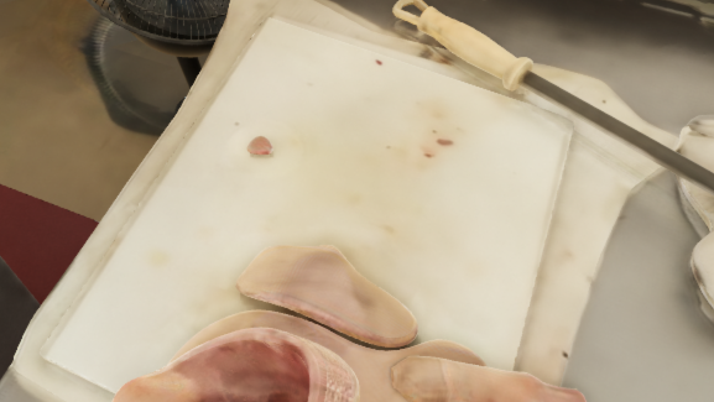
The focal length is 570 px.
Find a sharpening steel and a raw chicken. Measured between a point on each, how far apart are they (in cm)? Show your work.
Sharpening steel: pixel (516, 73), depth: about 46.3 cm
Raw chicken: pixel (274, 275), depth: about 37.4 cm
Difference across the image: about 25.6 cm
Depth difference = 46.3 - 37.4 = 8.9 cm
Distance = sqrt(difference across the image^2 + depth difference^2) = sqrt(25.6^2 + 8.9^2) = 27.1 cm
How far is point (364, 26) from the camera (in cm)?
53.7
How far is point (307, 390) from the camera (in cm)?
33.0
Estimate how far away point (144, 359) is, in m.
0.362
